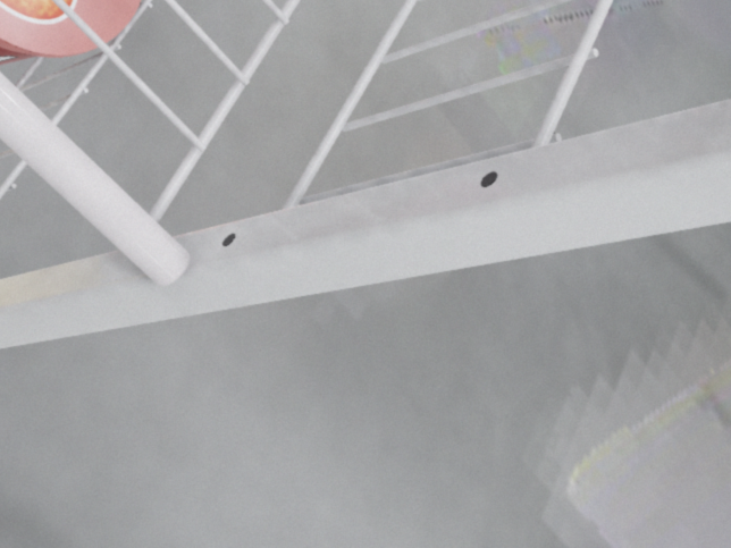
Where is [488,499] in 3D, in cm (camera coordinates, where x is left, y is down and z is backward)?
(-11.6, 21.2, -124.3)

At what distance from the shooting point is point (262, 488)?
1062 mm

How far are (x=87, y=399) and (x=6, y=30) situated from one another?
528mm

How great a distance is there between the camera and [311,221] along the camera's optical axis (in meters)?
0.276

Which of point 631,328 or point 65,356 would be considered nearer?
point 65,356

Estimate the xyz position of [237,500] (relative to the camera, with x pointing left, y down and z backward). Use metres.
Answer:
(0.100, 0.178, -1.044)

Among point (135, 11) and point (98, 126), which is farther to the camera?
point (98, 126)

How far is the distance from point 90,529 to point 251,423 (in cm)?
16.4

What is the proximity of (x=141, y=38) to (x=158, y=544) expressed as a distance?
390 mm

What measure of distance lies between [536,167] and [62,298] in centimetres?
15.4

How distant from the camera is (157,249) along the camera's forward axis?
0.969ft

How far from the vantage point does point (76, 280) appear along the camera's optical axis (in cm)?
34.0

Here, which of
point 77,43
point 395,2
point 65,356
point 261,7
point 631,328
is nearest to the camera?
point 77,43

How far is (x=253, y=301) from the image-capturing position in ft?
0.979

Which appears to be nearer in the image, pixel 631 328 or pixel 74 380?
pixel 74 380

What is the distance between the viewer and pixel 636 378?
1.430 m

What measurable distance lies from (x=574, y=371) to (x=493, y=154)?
1.116 m

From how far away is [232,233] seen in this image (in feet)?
0.978

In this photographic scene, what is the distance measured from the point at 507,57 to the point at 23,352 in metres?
0.635

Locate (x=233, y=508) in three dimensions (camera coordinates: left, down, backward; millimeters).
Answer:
(103, 183, -1040)

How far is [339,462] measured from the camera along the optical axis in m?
1.122

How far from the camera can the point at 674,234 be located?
4.983 feet

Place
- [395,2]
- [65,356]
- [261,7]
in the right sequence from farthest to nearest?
[395,2] > [261,7] > [65,356]
